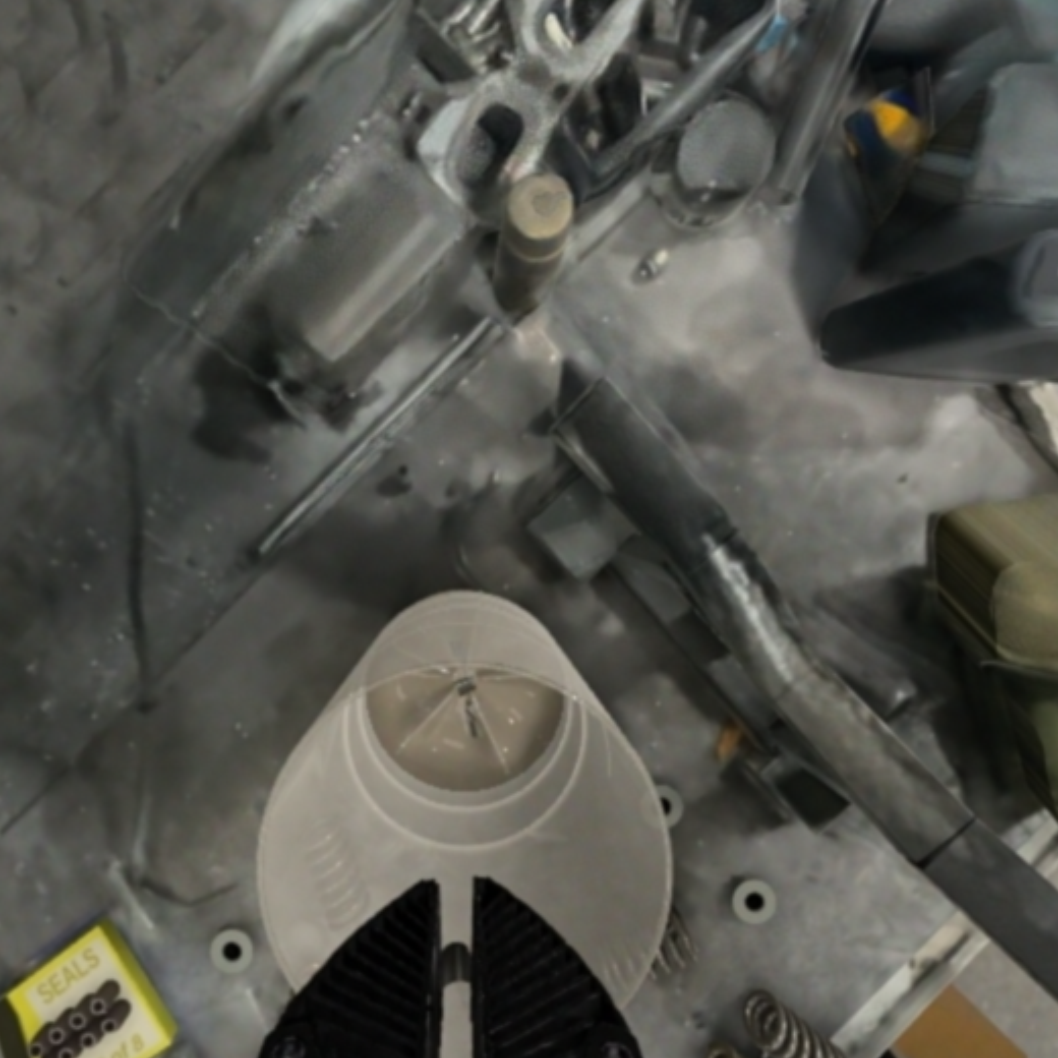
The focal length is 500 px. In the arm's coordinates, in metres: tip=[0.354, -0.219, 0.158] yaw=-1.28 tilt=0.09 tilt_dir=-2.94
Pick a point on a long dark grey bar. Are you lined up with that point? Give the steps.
Long dark grey bar: pixel (582, 525)
Where the gripper would land: (462, 694)
Error right in the picture ~ 0.069 m
Error up in the picture ~ 0.099 m
Picture right, in the arm's axes = (cos(yaw), sin(yaw)) = (cos(-1.28), sin(-1.28)) = (0.287, -0.958)
Picture up, in the arm's axes = (-sin(yaw), cos(yaw)) = (0.958, 0.287)
Move = error right * picture right + error up * picture up = 0.069 * (0.287, -0.958) + 0.099 * (0.958, 0.287) = (0.115, -0.038) m
Goal = tip + move = (0.354, -0.219) + (0.115, -0.038) = (0.469, -0.257) m
Distance to move = sqrt(0.115**2 + (-0.038)**2) = 0.121 m
Lined up (within 0.02 m)? 0.121 >= 0.02, so no
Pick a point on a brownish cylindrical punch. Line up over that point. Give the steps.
Brownish cylindrical punch: pixel (523, 253)
Where the gripper would land: (462, 694)
Error right in the picture ~ 0.032 m
Error up in the picture ~ 0.235 m
Picture right, in the arm's axes = (cos(yaw), sin(yaw)) = (cos(-1.28), sin(-1.28)) = (0.287, -0.958)
Picture up, in the arm's axes = (-sin(yaw), cos(yaw)) = (0.958, 0.287)
Move = error right * picture right + error up * picture up = 0.032 * (0.287, -0.958) + 0.235 * (0.958, 0.287) = (0.234, 0.037) m
Goal = tip + move = (0.354, -0.219) + (0.234, 0.037) = (0.588, -0.182) m
Distance to move = sqrt(0.234**2 + 0.037**2) = 0.237 m
Lined up to begin with (within 0.02 m)? 0.237 >= 0.02, so no
